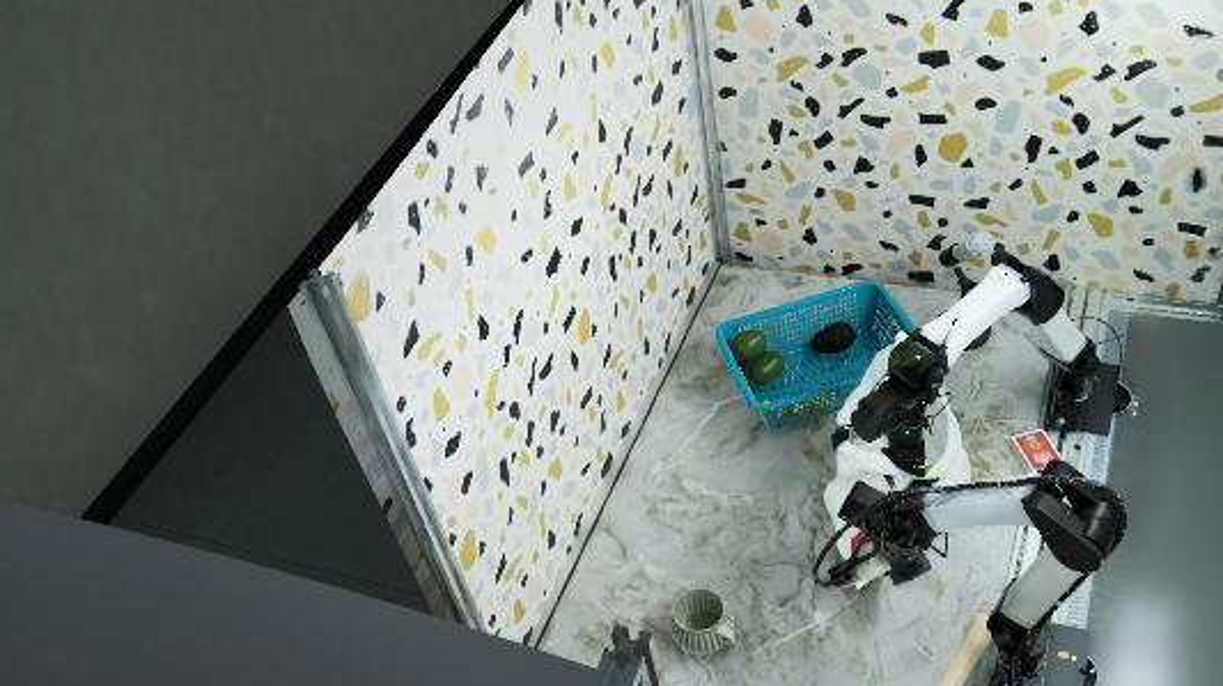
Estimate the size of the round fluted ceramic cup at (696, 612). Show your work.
Actual size ≈ 10.8 cm
Edges: (688, 591), (713, 651)
Size in pixels = √((713 - 688)² + (651 - 591)²) = 65 px
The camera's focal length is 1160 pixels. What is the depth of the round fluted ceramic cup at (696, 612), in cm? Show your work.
Distance from the camera = focal length · actual size / size in pixels = 1160 · 10.8 / 65 = 192.7 cm
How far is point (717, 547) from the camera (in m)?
2.080
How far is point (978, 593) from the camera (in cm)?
192.8
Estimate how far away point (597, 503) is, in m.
2.215
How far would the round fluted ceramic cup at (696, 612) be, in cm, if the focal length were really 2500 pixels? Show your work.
Distance from the camera = focal length · actual size / size in pixels = 2500 · 10.8 / 65 = 415.4 cm
